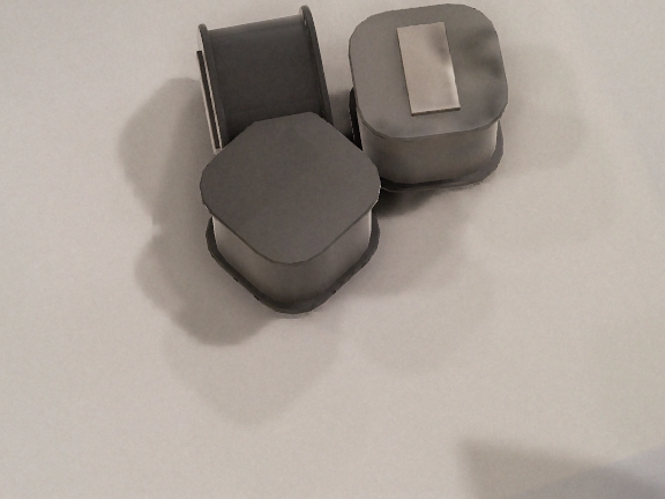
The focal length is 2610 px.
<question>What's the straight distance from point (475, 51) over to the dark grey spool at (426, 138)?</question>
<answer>2.0 cm</answer>
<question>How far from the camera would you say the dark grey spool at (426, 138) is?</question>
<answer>45.7 cm</answer>
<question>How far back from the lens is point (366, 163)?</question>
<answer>45.4 cm</answer>
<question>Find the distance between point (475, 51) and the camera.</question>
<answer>46.4 cm</answer>
